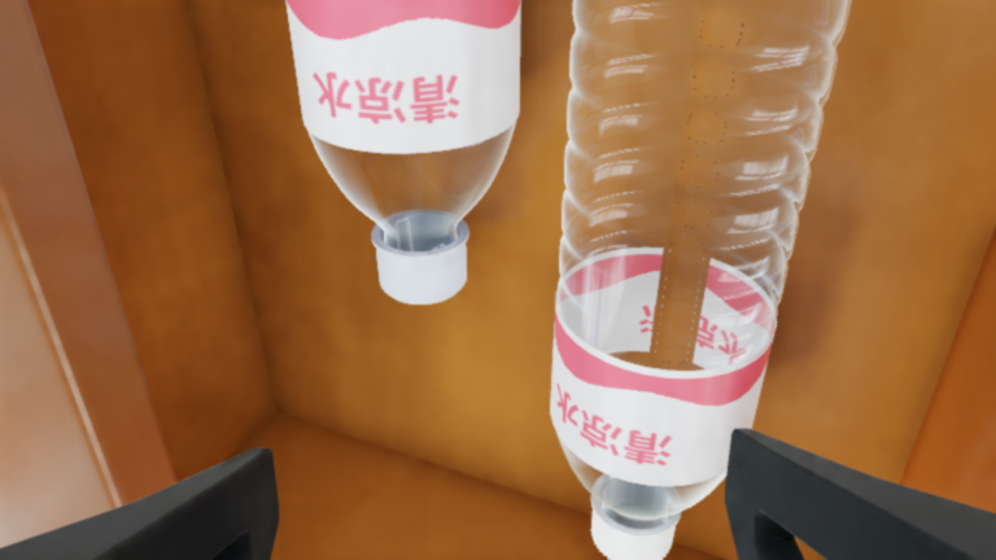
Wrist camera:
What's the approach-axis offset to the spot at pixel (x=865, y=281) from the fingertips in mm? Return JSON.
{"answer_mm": 121}
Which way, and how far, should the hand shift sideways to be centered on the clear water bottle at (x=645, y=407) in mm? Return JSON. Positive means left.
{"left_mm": -41}
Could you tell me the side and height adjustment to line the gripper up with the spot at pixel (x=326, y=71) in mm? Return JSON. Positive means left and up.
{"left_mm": 47, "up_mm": 52}
